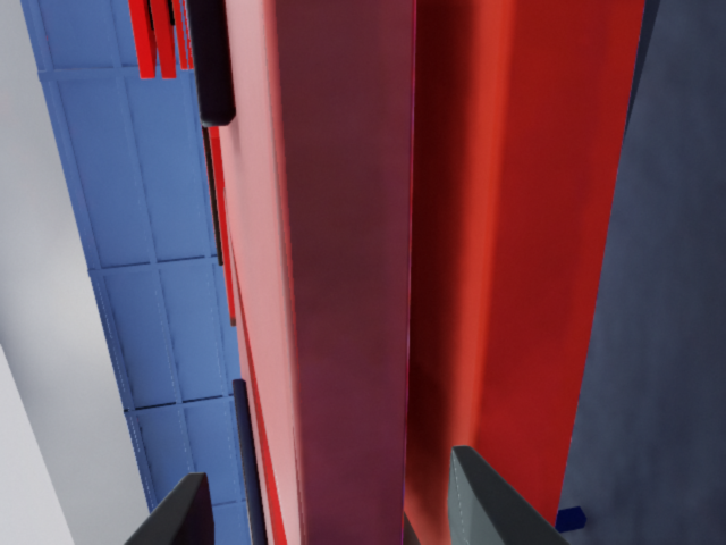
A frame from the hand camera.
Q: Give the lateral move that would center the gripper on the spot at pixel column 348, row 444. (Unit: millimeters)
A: 3 mm to the right
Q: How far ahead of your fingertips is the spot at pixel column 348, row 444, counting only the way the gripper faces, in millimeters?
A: ~12 mm
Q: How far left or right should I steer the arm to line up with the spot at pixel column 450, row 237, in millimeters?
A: 21 mm to the right
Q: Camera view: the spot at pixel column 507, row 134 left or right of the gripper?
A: right
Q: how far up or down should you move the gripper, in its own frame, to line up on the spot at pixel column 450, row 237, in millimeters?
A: 32 mm up
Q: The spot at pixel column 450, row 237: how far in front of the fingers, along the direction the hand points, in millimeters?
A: ~24 mm
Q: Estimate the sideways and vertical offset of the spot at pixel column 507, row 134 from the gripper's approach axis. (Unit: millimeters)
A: 26 mm to the right, 55 mm up
